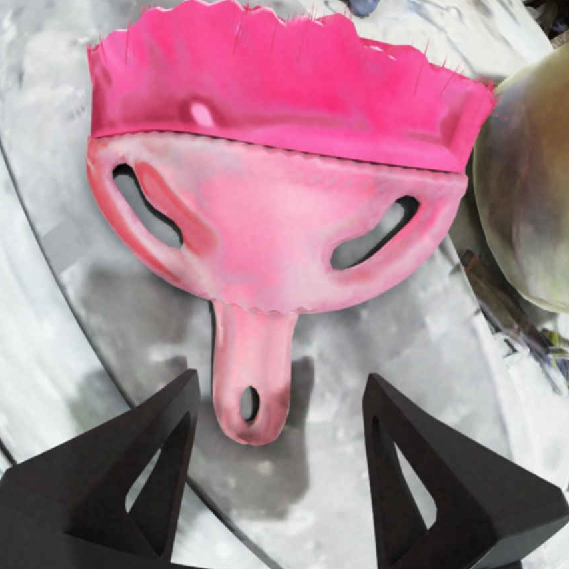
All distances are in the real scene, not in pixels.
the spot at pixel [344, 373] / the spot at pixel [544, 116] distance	5.9 in
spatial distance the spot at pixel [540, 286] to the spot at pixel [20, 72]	11.8 in
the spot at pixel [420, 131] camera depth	4.6 in
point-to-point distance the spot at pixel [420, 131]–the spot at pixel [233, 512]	7.8 in
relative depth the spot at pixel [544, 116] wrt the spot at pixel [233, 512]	-1.8 in
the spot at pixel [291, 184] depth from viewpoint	4.9 in
